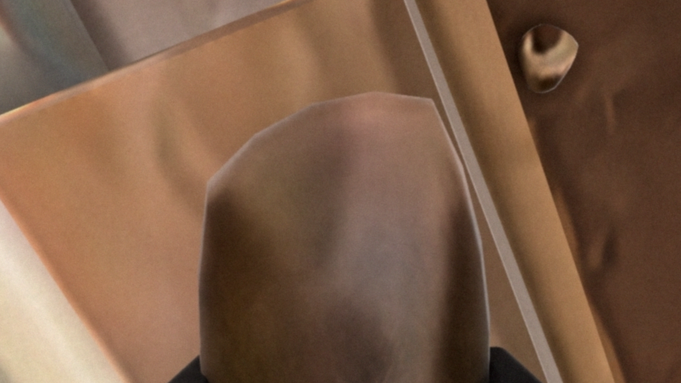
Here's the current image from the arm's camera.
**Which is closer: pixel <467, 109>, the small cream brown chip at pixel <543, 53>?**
pixel <467, 109>

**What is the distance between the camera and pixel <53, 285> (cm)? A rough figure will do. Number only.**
20

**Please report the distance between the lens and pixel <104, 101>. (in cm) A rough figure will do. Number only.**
16

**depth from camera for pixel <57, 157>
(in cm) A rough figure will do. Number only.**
16

